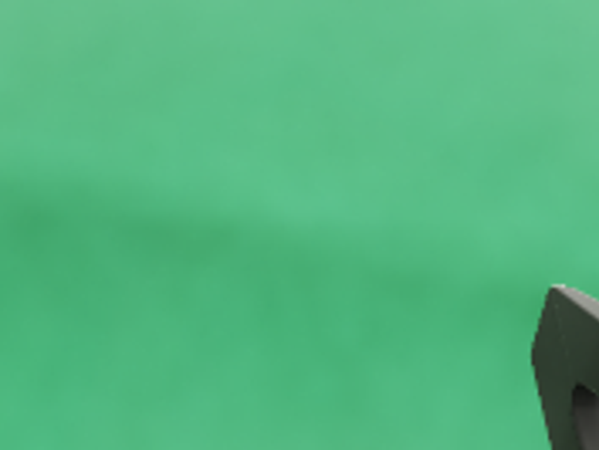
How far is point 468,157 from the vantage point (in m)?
1.108

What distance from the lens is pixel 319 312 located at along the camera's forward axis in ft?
3.142

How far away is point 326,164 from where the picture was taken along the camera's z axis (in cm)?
107.4

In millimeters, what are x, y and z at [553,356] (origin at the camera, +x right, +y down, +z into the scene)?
(36, 19, 125)

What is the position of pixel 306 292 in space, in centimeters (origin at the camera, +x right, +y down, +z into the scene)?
(0.5, 7.8, 97.0)

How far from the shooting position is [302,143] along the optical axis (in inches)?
42.80

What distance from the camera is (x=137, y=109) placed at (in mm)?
1084

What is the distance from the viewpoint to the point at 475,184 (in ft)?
3.561

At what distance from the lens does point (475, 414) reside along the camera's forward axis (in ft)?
3.005

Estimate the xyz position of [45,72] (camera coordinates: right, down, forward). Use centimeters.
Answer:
(-33.8, -20.2, 110.0)

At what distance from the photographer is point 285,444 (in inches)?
34.21

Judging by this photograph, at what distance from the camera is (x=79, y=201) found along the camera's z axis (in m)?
0.997
